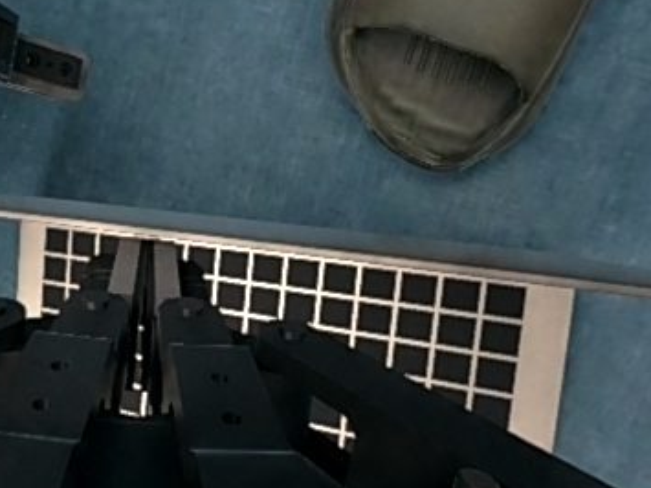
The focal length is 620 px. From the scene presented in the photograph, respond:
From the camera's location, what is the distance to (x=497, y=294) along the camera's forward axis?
33.1cm

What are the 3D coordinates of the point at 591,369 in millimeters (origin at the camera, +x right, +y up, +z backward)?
(113, -56, -340)

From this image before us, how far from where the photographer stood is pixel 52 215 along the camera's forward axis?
0.457ft

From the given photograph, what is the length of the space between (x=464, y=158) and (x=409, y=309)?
7.9 centimetres

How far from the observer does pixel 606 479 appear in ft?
1.13

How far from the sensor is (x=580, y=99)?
327 millimetres

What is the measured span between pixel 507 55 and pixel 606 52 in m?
0.06

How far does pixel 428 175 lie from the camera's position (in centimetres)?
33.7

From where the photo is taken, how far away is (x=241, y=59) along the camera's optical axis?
0.34 m

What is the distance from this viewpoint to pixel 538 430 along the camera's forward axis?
0.34 m

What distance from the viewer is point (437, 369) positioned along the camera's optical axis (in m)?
0.34

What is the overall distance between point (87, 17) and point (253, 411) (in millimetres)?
339

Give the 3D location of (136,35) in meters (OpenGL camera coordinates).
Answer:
(-0.114, 0.124, -0.344)

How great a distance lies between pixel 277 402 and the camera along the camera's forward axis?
11.1 centimetres

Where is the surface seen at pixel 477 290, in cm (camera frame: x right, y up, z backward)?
(6.4, -2.1, -33.2)
